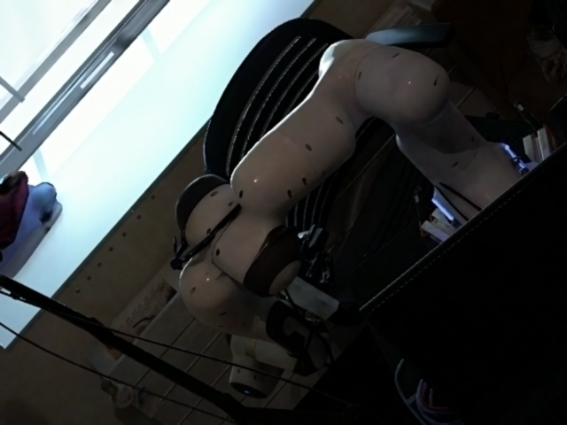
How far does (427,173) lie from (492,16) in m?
0.934

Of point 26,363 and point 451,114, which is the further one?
point 26,363

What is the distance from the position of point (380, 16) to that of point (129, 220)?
2.326ft

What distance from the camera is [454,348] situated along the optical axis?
234.1 cm

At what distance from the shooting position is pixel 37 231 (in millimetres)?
3622

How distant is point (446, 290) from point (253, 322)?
0.435 metres

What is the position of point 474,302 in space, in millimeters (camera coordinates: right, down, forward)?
(267, 126, 2320)

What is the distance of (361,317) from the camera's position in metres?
3.413

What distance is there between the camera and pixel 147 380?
11.530 ft

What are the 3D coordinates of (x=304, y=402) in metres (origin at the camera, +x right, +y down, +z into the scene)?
(0.049, 0.447, 3.896)

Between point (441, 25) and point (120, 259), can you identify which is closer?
point (441, 25)

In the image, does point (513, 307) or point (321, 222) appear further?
point (321, 222)

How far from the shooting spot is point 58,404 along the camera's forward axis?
3.580 metres

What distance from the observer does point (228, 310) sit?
2557 millimetres

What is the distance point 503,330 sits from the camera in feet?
7.669

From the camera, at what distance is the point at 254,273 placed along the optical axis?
2.455 metres

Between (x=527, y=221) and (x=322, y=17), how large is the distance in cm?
136.3
